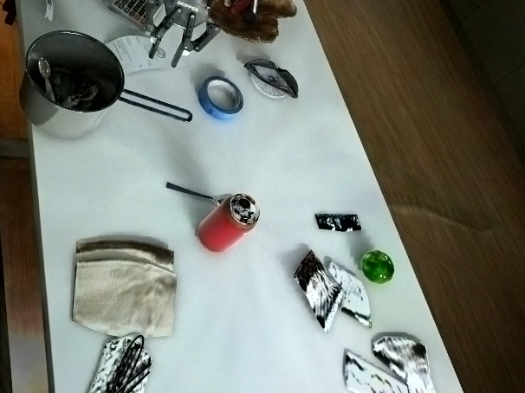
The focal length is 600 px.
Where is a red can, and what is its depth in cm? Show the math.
Pixel: (212, 235)
Opposite edges: (215, 208), (241, 237)
Size in the image = √((241 − 215)² + (237 − 208)²) = 39 px
True size ≈ 6.4 cm
Distance = focal length × true size ÷ size in the image = 600 × 6.4 ÷ 39 = 98.5 cm
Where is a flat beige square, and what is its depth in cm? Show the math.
Pixel: (138, 279)
Opposite edges: (73, 284), (175, 291)
Size in the image = √((175 − 73)² + (291 − 284)²) = 102 px
True size ≈ 16.8 cm
Distance = focal length × true size ÷ size in the image = 600 × 16.8 ÷ 102 = 98.8 cm
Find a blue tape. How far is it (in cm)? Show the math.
Pixel: (218, 115)
Opposite edges: (204, 82), (236, 114)
Size in the image = √((236 − 204)² + (114 − 82)²) = 45 px
True size ≈ 9.4 cm
Distance = focal length × true size ÷ size in the image = 600 × 9.4 ÷ 45 = 125.3 cm
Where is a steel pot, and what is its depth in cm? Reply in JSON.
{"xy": [69, 66], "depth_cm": 114.2}
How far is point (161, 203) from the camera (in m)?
1.081
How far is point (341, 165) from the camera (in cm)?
132.6
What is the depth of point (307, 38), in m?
1.526
